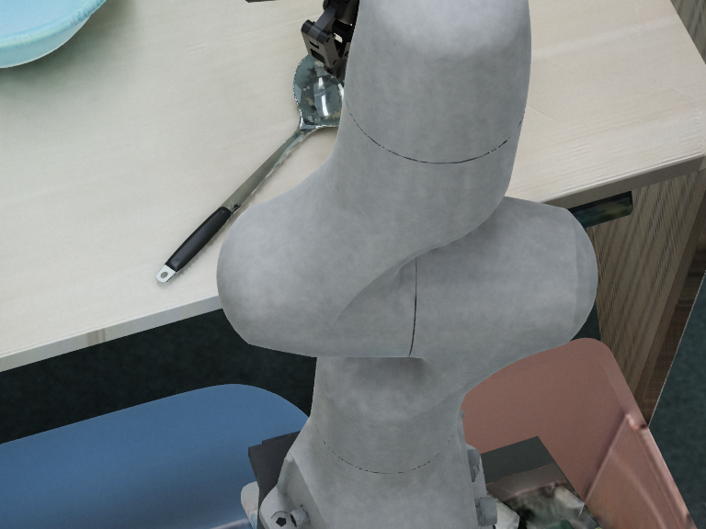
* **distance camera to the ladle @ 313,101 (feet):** 6
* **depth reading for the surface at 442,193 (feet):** 4
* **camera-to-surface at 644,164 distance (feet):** 6
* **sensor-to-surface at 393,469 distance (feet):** 5
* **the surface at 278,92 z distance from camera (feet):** 6
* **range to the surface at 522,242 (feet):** 5
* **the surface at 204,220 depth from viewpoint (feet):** 6
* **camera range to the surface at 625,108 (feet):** 6
